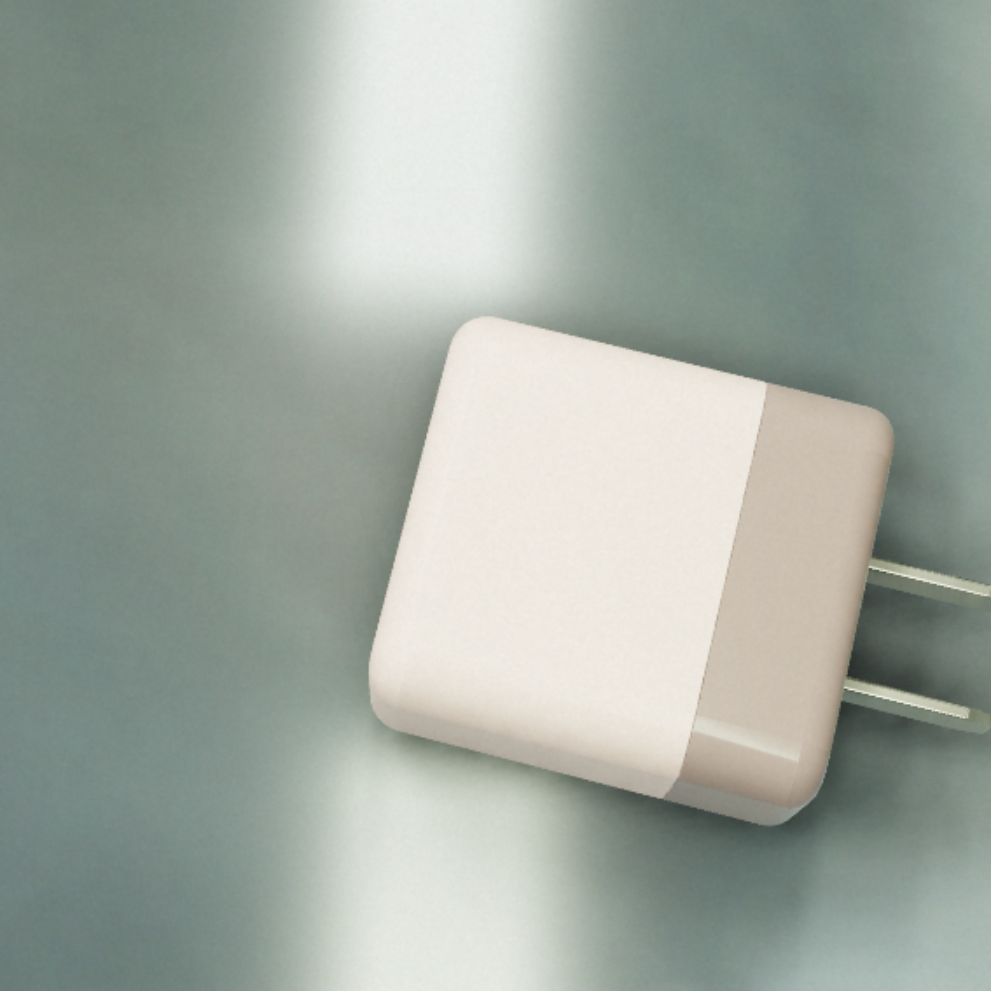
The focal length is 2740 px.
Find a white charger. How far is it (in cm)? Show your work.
Position in the image: (630, 516)
Edges: (653, 796), (759, 381)
Size in pixels = √((759 - 653)² + (796 - 381)²) = 428 px
Physical size ≈ 4.3 cm
Depth = focal length · physical size / size in pixels = 2740 · 4.3 / 428 = 27.5 cm
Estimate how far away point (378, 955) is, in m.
0.286
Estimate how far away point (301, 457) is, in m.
0.302
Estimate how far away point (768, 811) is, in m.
0.273
